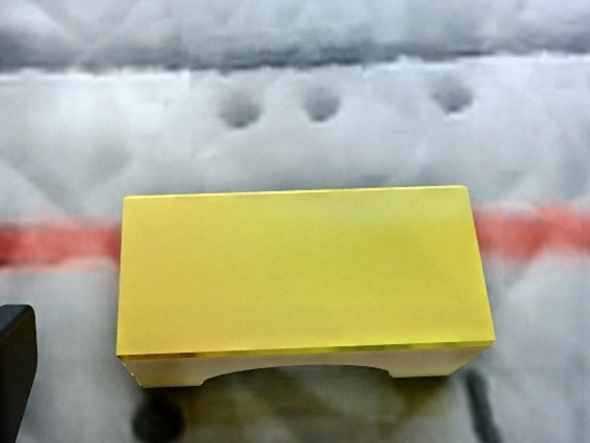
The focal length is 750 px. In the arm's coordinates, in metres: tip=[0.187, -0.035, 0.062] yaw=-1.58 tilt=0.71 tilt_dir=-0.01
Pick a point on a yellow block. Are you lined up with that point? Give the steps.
Yellow block: at (203, 319)
Spot straight below the gripper: (316, 350)
Error right in the image ≈ -0.017 m
Error up in the image ≈ 0.005 m
Image right, in the arm's axes = (cos(yaw), sin(yaw)) = (cos(-1.58), sin(-1.58)) = (-0.009, -1.000)
Image up, in the arm's axes = (-sin(yaw), cos(yaw)) = (1.000, -0.009)
Move = error right × image right + error up × image up = -0.017 × (-0.009, -1.000) + 0.005 × (1.000, -0.009) = (0.005, 0.017) m
New position = tip + move = (0.187, -0.035) + (0.005, 0.017) = (0.192, -0.018) m
Distance to move = √(0.005² + 0.017²) = 0.018 m
Lined up (within 0.02 m)? 0.018 < 0.02, so yes
